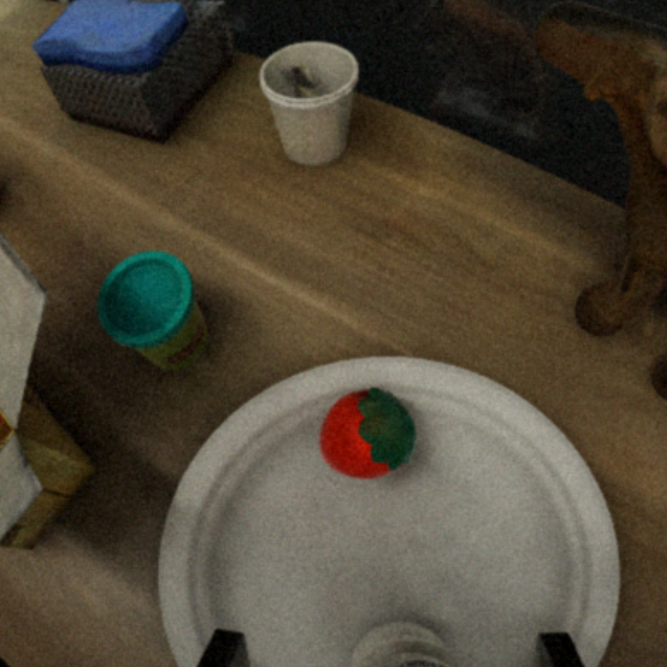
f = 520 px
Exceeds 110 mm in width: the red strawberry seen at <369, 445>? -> No.
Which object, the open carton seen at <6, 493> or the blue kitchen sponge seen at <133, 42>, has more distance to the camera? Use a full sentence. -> Of the open carton seen at <6, 493> and the blue kitchen sponge seen at <133, 42>, the more distant from the viewpoint is the blue kitchen sponge.
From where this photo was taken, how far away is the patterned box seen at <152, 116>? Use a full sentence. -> The range from the camera to the patterned box seen at <152, 116> is 324 mm.
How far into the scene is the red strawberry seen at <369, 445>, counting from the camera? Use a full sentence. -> From where the picture was taken, the red strawberry seen at <369, 445> is about 216 mm away.
